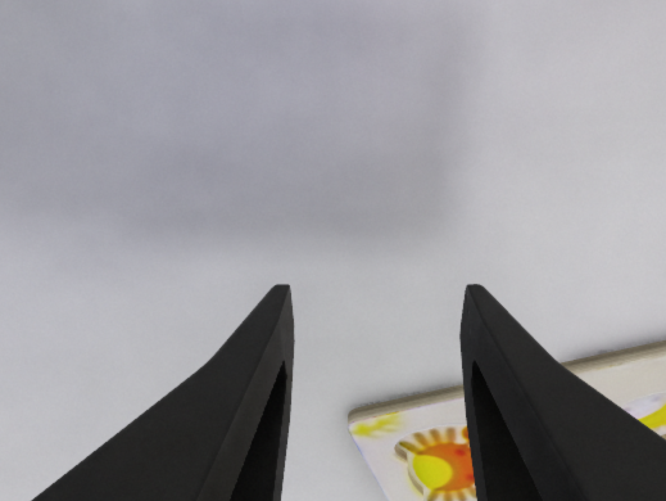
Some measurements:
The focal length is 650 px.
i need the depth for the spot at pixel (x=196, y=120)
Looks like 16.4 centimeters.
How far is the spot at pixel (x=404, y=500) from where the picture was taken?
25.7 centimeters from the camera.
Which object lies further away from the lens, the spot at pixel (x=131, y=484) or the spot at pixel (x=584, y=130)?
Farther: the spot at pixel (x=584, y=130)
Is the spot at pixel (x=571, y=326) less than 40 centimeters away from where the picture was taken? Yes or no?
Yes.
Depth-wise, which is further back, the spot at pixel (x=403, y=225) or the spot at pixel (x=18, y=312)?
Looks like the spot at pixel (x=18, y=312).
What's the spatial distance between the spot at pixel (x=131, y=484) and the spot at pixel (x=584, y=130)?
Around 13.7 centimeters, point to point.
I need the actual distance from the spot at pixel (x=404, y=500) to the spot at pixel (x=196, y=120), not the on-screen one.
approx 17.3 centimeters
